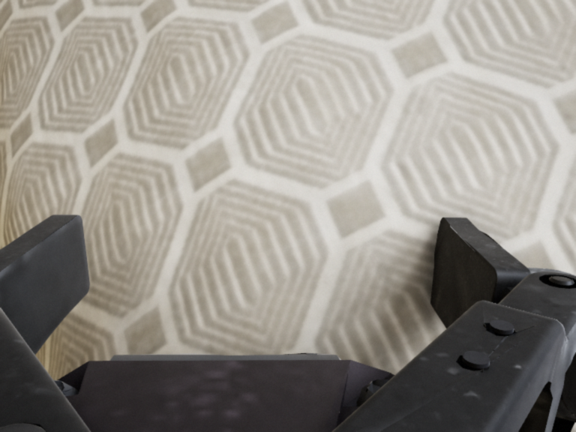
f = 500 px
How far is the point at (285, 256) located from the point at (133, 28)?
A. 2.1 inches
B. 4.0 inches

B

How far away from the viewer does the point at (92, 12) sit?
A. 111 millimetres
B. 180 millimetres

B

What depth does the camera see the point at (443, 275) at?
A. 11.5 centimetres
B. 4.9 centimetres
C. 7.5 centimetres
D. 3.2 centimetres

A

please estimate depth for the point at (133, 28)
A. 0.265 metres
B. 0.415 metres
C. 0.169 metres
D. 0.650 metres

C

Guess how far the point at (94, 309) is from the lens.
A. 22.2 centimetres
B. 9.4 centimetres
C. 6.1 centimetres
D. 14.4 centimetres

D

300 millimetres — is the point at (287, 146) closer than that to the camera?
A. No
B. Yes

B

